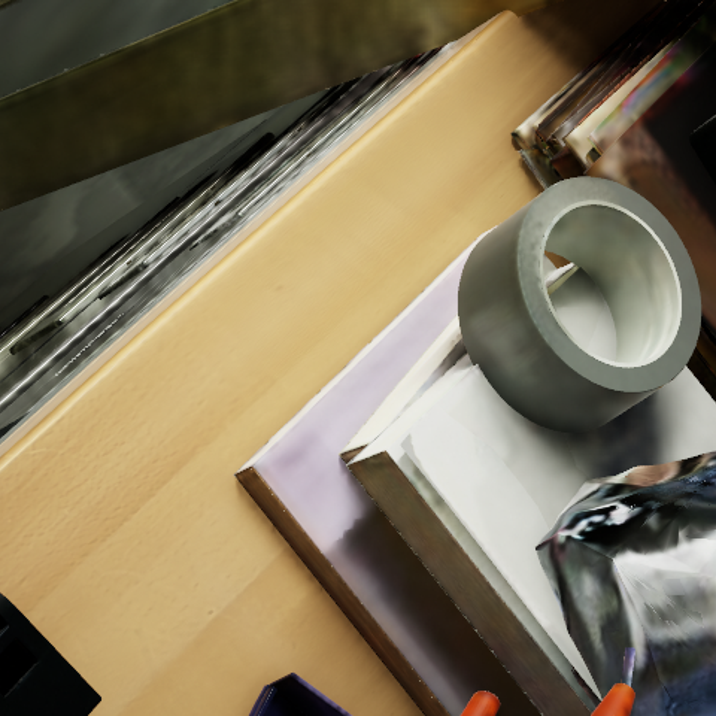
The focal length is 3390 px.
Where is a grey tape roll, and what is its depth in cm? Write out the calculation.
Pixel: (581, 391)
Edges: (512, 214), (648, 396)
Apparent size = √((648 − 512)² + (396 − 214)²) = 227 px
Physical size ≈ 10.3 cm
Distance from the camera = focal length × physical size ÷ apparent size = 3390 × 10.3 ÷ 227 = 153.8 cm
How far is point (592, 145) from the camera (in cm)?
164.1
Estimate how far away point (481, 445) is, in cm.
152.9
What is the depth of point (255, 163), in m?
1.843
